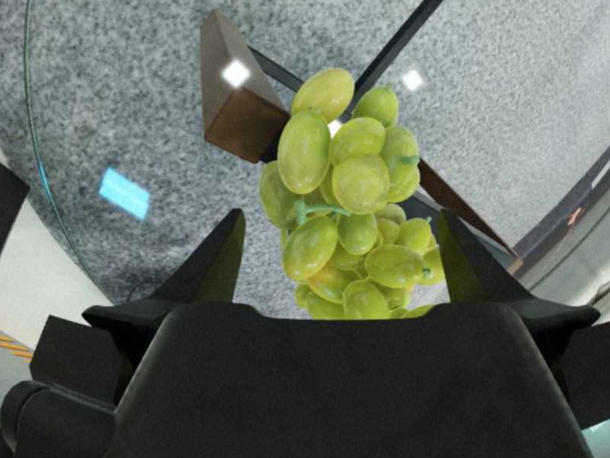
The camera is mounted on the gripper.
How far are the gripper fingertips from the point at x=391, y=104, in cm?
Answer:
5.6 centimetres
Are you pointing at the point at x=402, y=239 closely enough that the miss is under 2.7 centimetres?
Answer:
No
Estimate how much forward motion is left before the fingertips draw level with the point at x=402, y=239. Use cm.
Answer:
1.2 centimetres
